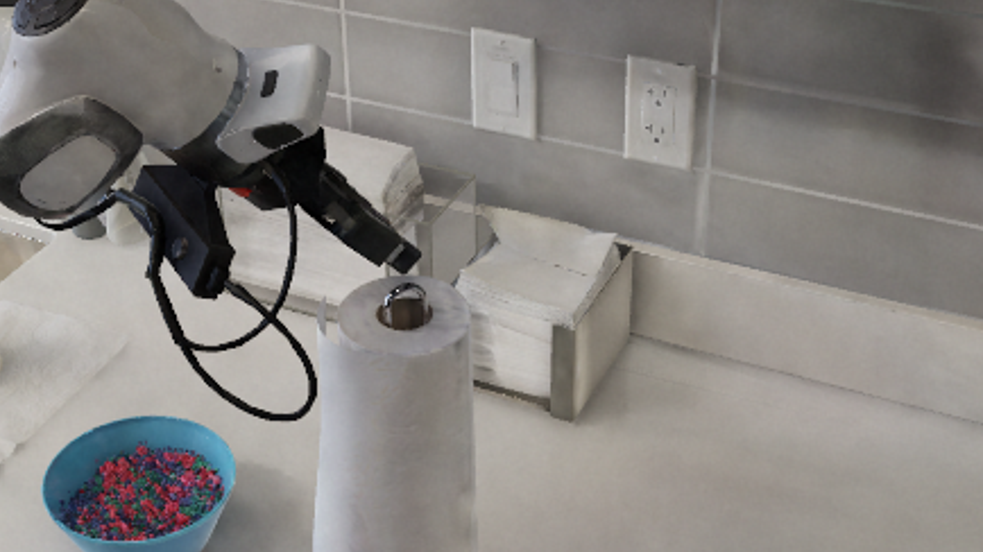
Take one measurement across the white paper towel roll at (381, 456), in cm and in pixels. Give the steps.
Real size ≈ 12.0 cm
Edge pixels: (319, 456), (475, 456)
Size in the image = 475 − 319 = 156 px
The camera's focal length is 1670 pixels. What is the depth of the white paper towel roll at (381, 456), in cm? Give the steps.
Depth = focal length × real size ÷ size in the image = 1670 × 12.0 ÷ 156 = 128.5 cm
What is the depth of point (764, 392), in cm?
164.5
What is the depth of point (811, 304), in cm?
161.4
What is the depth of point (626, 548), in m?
1.471
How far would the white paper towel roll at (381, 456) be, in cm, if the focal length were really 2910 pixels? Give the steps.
Depth = focal length × real size ÷ size in the image = 2910 × 12.0 ÷ 156 = 223.8 cm
